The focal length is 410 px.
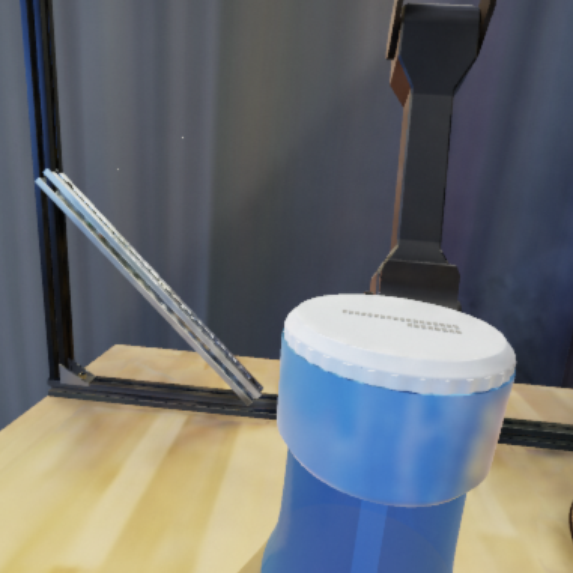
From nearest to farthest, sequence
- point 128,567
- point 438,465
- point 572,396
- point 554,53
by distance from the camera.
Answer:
1. point 438,465
2. point 128,567
3. point 572,396
4. point 554,53

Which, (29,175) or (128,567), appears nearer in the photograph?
(128,567)

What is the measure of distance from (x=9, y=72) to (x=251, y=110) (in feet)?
1.72

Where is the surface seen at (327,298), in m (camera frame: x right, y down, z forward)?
(0.009, 0.003, 0.088)

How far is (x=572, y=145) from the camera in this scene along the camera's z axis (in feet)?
2.52

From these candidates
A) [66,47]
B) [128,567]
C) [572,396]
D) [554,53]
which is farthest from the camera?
[66,47]

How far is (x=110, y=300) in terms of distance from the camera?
3.148 ft

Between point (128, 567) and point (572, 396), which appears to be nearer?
point (128, 567)

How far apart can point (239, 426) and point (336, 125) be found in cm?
62.9

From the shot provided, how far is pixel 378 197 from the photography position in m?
0.83

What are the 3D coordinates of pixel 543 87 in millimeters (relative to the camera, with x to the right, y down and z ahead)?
(472, -363, 756)

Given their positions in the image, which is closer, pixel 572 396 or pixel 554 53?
pixel 572 396

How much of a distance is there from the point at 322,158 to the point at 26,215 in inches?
26.97

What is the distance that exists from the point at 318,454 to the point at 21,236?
43.14 inches

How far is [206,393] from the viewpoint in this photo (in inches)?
16.57

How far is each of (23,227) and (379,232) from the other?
80.9 centimetres

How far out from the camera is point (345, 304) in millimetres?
84

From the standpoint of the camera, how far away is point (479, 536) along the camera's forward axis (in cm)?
29.0

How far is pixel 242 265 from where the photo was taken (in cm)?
90.4

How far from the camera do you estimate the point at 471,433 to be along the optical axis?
6.0cm

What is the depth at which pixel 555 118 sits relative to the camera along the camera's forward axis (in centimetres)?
76.6

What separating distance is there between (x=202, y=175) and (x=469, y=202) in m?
0.55

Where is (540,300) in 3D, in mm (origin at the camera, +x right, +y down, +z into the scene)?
(522, 29, 832)
